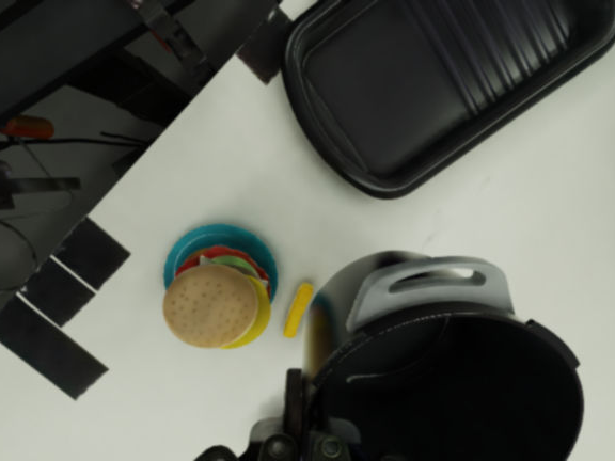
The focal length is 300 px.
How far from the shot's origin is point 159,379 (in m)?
0.292

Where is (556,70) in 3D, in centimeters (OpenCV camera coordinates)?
(18.7, -12.0, 22.9)

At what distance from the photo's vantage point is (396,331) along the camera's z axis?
0.202 metres

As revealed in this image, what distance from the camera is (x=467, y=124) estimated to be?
0.832 ft

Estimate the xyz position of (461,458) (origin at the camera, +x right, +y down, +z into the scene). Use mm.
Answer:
(80, 119, 158)

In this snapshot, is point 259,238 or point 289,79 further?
point 259,238

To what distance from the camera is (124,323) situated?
0.280 metres

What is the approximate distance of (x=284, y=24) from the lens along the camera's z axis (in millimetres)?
239

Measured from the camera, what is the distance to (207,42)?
936 millimetres

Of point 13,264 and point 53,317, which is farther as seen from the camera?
point 13,264

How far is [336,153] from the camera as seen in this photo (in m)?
0.229

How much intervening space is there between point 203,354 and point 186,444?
0.342 feet

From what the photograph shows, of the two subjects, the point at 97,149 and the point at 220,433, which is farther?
the point at 97,149

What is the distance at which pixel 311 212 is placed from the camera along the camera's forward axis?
0.270 m

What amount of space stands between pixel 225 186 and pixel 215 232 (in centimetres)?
4.1

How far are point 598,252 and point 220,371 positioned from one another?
1.252ft

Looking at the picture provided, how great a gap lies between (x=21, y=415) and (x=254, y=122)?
36.6cm
